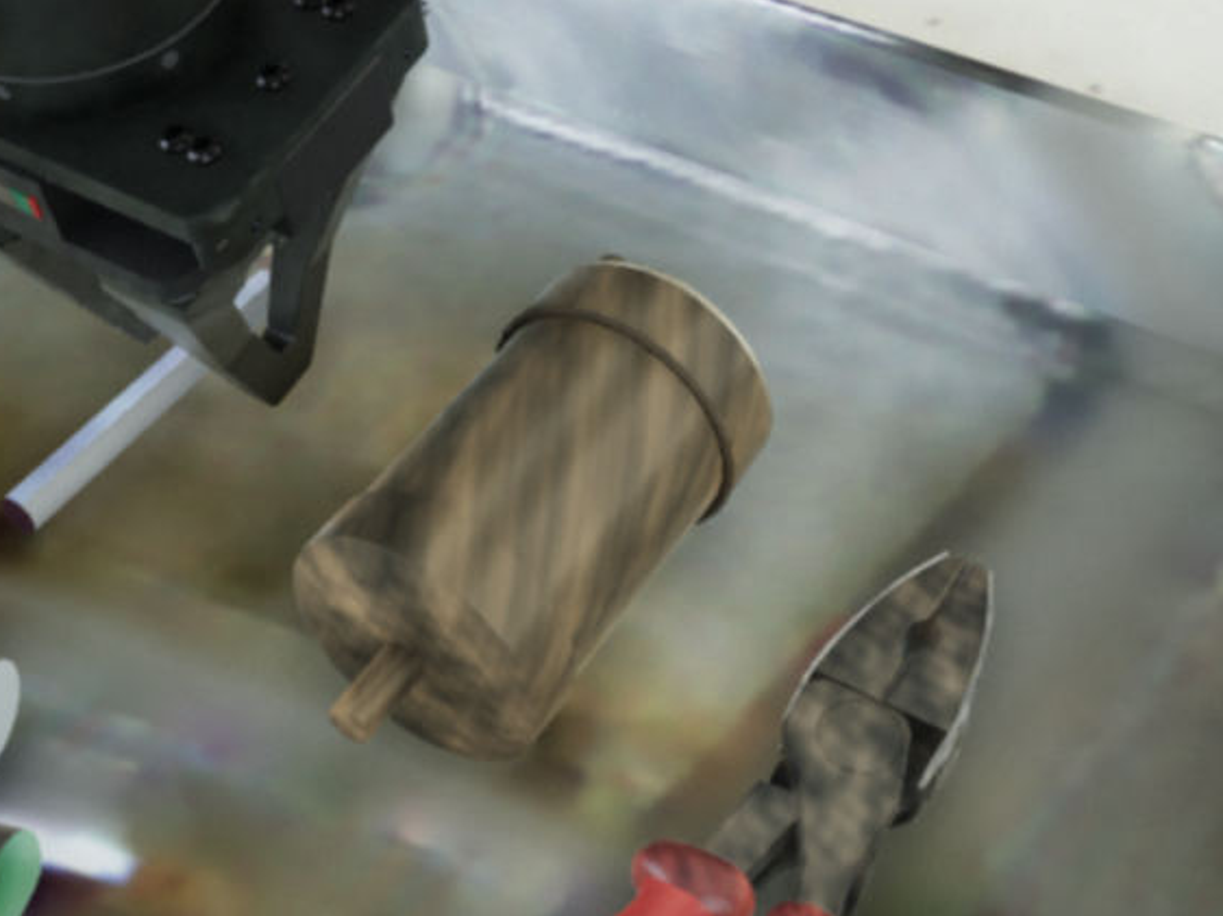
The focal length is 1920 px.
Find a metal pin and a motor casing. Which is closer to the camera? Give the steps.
Metal pin: at (46, 499), depth ≈ 38.2 cm
Motor casing: at (449, 599), depth ≈ 31.0 cm
Depths: 31.0 < 38.2
Answer: motor casing
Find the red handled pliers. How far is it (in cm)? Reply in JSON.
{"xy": [904, 723], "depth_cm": 33.1}
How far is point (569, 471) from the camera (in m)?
0.329
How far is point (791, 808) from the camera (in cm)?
32.1
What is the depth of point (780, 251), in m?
0.441
